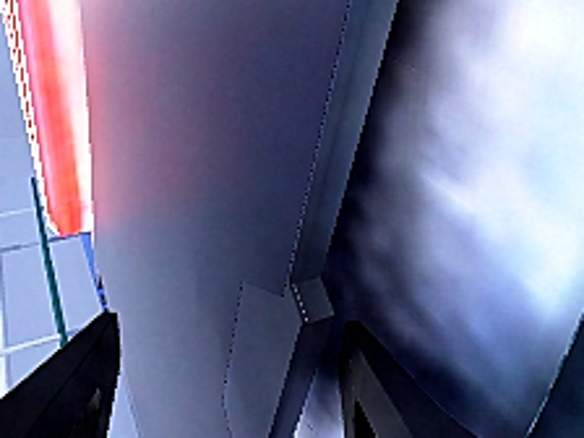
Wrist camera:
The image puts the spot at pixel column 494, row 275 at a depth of 7.8 cm.
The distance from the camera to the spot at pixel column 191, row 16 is 9.5 cm.
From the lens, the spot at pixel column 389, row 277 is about 9.9 cm away.
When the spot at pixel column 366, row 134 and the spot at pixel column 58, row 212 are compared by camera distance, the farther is the spot at pixel column 58, row 212.
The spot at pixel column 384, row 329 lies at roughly 10.5 cm from the camera.
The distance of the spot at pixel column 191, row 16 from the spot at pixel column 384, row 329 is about 7.2 cm.
